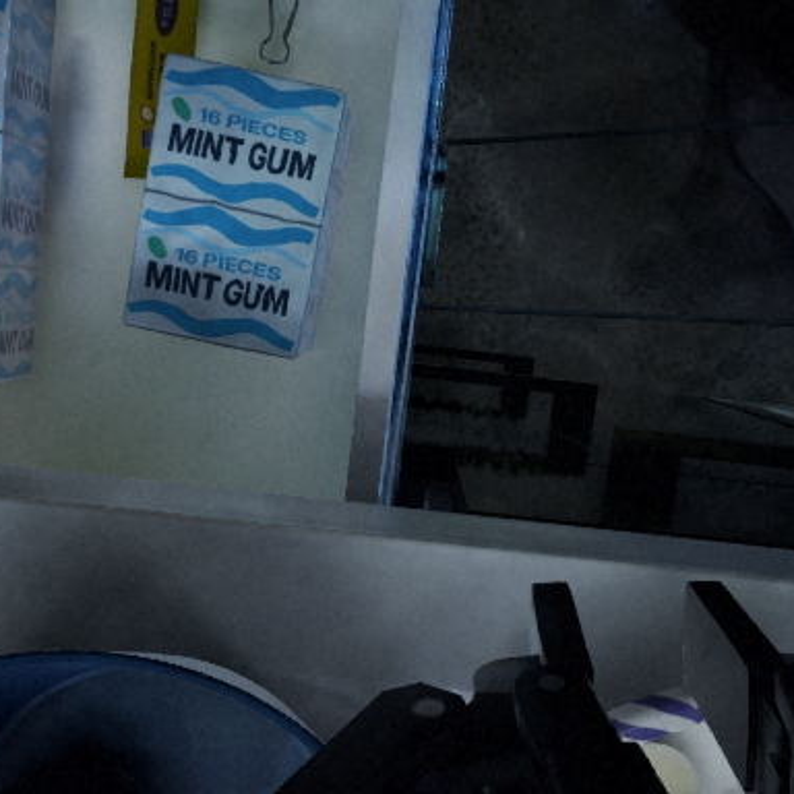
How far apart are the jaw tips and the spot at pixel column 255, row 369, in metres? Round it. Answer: Something like 0.27 m.
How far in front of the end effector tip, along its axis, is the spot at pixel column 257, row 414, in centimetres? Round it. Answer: About 24 cm.
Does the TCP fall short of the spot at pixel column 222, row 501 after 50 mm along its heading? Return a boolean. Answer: True
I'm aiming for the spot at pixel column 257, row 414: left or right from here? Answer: Easy: left.
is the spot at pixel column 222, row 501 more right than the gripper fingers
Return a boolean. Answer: False
